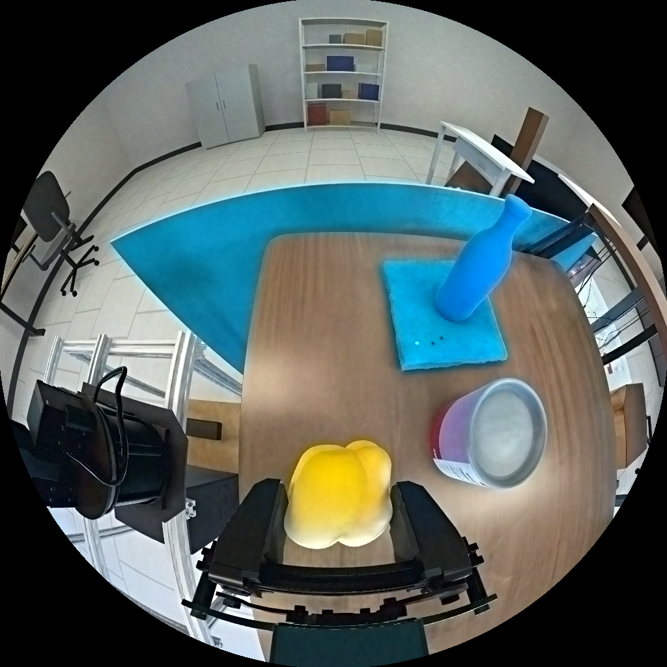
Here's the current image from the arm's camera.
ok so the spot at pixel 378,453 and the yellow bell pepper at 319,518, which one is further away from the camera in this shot The spot at pixel 378,453.
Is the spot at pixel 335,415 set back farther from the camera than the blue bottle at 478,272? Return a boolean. True
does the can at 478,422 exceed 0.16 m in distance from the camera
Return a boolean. False
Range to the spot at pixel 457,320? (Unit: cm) 16.8 cm.
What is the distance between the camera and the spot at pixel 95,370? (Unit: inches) 7.8 in.
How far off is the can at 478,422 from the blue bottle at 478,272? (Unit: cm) 9.0 cm.
